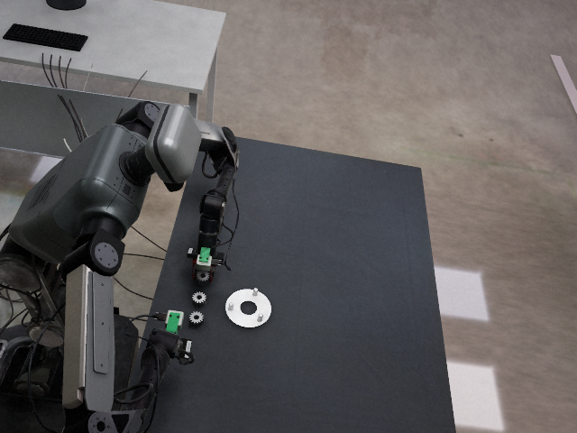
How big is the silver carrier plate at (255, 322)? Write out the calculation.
Physical size: about 13.7 cm
Edge pixels: (225, 312), (270, 306)
Apparent size = sqrt((270 - 225)^2 + (312 - 306)^2) = 45 px
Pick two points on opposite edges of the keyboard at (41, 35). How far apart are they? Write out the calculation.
Physical size: about 36.2 cm
Edge pixels: (7, 30), (84, 43)
Apparent size = sqrt((84 - 7)^2 + (43 - 30)^2) = 78 px
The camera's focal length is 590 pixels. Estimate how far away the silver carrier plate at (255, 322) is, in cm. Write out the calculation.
Distance from the camera = focal length * physical size / apparent size = 590 * 13.7 / 45 = 179.6 cm
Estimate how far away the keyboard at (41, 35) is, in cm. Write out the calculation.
Distance from the camera = focal length * physical size / apparent size = 590 * 36.2 / 78 = 273.8 cm
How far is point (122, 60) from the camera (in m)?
2.81
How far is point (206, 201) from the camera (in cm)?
171.8
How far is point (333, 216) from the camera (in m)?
2.11
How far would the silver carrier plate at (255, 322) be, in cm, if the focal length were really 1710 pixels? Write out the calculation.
Distance from the camera = focal length * physical size / apparent size = 1710 * 13.7 / 45 = 520.6 cm
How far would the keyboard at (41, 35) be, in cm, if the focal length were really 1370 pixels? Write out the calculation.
Distance from the camera = focal length * physical size / apparent size = 1370 * 36.2 / 78 = 635.8 cm
